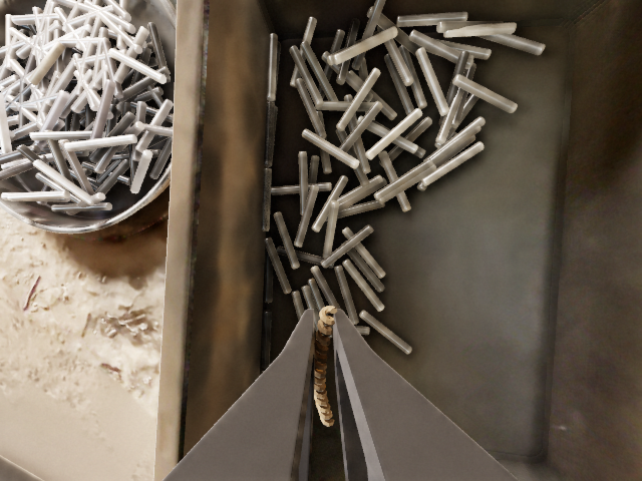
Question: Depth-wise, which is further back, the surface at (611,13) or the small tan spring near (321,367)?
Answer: The surface at (611,13) is further.

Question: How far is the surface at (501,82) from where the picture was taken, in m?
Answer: It's roughly 0.239 m from the lens.

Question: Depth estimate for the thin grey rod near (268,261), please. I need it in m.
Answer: Estimated at 0.264 m.

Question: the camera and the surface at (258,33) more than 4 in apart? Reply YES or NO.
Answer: YES

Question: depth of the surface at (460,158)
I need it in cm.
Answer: Looks like 23.3 cm.

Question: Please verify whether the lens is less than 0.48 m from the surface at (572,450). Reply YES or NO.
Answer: YES

